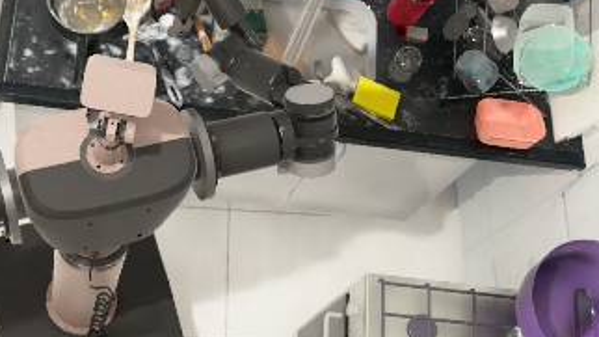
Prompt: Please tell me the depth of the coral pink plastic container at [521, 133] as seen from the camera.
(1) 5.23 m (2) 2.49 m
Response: (2) 2.49 m

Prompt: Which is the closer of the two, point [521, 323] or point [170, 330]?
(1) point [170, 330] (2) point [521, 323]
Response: (2) point [521, 323]

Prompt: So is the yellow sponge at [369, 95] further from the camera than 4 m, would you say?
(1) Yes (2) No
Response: (2) No

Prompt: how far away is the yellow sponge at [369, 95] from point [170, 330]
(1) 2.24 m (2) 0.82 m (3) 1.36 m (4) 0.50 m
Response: (2) 0.82 m

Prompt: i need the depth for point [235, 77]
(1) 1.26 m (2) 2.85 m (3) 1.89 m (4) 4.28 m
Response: (3) 1.89 m

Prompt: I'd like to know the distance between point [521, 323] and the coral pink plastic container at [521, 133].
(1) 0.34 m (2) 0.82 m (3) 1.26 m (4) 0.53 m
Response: (4) 0.53 m

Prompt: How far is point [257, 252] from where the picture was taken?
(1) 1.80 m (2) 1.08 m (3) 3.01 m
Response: (3) 3.01 m

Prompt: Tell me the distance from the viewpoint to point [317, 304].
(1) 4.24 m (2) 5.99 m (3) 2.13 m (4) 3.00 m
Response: (4) 3.00 m

